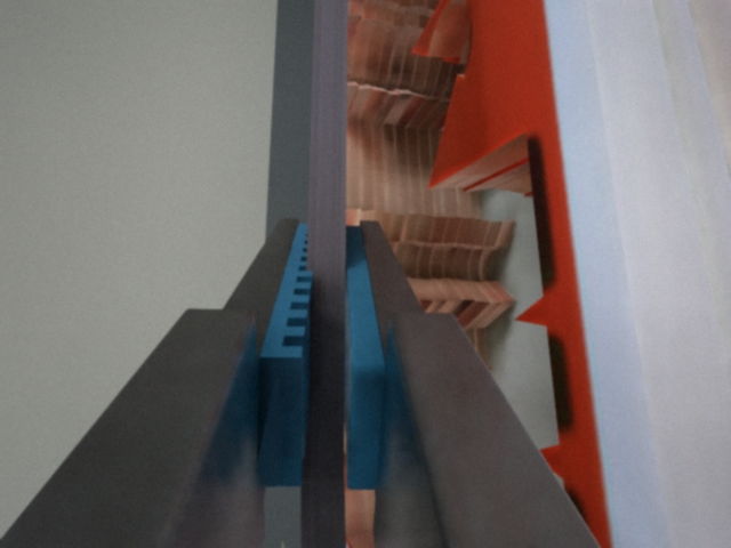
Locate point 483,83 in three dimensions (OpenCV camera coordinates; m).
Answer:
(0.032, -0.051, 0.121)

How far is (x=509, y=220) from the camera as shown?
1.293ft

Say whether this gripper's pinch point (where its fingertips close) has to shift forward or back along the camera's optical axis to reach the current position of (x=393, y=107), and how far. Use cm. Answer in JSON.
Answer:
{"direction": "forward", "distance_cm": 33.4}

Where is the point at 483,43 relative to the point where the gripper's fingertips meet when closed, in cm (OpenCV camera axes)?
(3.9, -6.0, 3.3)

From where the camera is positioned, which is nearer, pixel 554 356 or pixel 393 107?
pixel 554 356

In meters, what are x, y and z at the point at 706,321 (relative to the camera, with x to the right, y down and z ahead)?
(0.053, 0.007, 0.070)

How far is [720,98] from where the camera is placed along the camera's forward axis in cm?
8.7

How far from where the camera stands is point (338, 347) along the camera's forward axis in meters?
0.061

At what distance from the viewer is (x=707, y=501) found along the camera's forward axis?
0.206ft

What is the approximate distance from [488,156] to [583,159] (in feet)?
0.135

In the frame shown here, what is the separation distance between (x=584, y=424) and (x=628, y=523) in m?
0.015

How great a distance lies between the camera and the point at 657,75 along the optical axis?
3.18 inches

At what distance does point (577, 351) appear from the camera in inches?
3.13

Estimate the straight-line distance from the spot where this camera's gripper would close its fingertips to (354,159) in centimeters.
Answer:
37.1

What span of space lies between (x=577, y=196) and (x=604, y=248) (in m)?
0.012

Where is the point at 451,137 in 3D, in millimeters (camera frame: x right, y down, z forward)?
(27, -43, 141)

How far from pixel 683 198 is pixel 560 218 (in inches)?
0.76

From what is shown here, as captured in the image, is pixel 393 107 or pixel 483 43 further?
pixel 393 107

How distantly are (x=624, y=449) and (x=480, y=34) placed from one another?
109 millimetres

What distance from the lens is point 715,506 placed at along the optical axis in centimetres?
6.3

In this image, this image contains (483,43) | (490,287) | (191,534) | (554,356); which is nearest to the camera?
(191,534)

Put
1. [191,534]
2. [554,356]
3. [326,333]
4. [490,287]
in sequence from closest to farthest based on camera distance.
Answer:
1. [191,534]
2. [326,333]
3. [554,356]
4. [490,287]

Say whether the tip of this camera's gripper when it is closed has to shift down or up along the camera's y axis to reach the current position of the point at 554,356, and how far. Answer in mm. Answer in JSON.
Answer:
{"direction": "down", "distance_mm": 18}

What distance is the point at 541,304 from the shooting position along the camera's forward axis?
9.0 centimetres

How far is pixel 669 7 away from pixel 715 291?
0.187 ft

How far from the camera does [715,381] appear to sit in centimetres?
6.8
